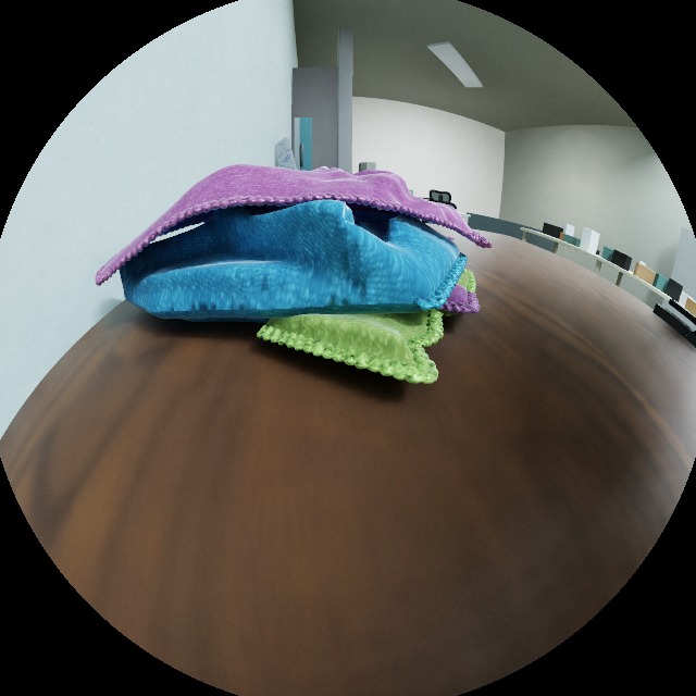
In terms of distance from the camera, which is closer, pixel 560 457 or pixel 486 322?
pixel 560 457

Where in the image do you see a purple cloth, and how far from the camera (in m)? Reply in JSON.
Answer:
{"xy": [251, 179], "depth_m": 0.094}

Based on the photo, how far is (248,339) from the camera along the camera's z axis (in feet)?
0.346

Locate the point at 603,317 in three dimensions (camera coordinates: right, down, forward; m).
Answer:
(0.234, -0.028, 0.144)

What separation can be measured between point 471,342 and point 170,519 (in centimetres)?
12.6

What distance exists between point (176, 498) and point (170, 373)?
5.7cm

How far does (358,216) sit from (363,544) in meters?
0.207

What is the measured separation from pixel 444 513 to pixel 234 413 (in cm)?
6.4

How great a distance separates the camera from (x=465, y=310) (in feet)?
0.329

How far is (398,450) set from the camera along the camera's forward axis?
0.061 meters

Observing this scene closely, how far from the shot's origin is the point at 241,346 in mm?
101

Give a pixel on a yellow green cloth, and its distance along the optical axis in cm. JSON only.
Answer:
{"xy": [377, 337], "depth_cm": 7.6}

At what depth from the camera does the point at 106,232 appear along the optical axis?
129mm

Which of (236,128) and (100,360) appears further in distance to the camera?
(236,128)

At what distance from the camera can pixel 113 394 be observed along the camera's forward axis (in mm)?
71

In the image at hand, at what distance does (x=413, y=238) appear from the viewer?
4.05 inches

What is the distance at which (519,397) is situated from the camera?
2.94 inches

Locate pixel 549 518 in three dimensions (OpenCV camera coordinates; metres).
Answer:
(0.051, 0.043, 0.038)
